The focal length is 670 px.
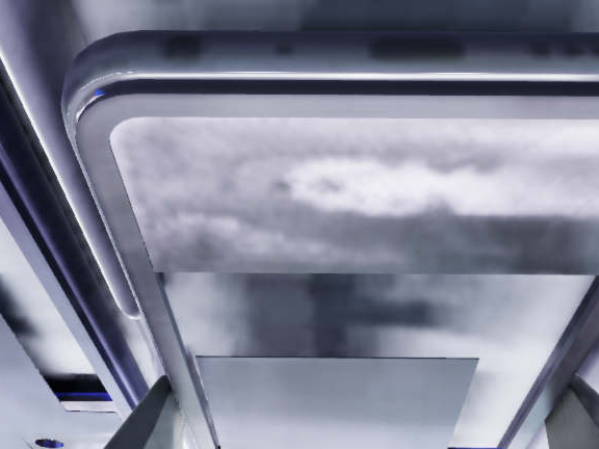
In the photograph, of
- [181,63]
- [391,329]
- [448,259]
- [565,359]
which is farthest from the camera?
[391,329]

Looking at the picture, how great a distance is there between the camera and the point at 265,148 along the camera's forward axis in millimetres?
72

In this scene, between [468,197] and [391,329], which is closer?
[468,197]

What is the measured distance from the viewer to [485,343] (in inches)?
5.77

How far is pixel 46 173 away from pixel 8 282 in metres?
0.035

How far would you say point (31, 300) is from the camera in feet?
0.443

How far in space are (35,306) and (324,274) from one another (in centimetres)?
5.9

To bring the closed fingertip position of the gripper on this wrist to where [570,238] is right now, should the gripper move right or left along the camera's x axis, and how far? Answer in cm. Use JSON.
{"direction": "right", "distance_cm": 2.1}

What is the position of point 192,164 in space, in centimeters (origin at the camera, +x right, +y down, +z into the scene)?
(-1.2, -0.7, 7.4)

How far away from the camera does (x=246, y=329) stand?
143 millimetres

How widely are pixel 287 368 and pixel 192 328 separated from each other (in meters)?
0.034

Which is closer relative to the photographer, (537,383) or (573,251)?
(573,251)

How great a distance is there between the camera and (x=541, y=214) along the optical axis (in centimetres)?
7.9

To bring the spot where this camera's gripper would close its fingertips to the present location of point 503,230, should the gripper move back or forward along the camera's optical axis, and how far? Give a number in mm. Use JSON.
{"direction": "back", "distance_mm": 49}

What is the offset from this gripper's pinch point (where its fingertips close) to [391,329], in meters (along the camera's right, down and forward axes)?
(0.007, -0.011, 0.011)

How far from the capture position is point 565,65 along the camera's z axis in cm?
6.4

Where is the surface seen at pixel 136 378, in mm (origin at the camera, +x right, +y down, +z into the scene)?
(-37, 35, 154)

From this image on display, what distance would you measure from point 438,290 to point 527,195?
55 mm

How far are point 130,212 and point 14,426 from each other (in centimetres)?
11.4

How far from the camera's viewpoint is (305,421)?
132 mm

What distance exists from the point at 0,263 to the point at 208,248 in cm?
5.8

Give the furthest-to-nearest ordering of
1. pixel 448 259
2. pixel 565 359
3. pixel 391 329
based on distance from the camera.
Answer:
pixel 391 329
pixel 565 359
pixel 448 259

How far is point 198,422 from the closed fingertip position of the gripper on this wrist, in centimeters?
3.3

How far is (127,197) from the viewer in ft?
0.258

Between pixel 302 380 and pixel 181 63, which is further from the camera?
pixel 302 380

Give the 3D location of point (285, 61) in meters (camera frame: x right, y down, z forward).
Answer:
(-0.001, -0.016, 0.065)

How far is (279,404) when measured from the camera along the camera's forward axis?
0.127m
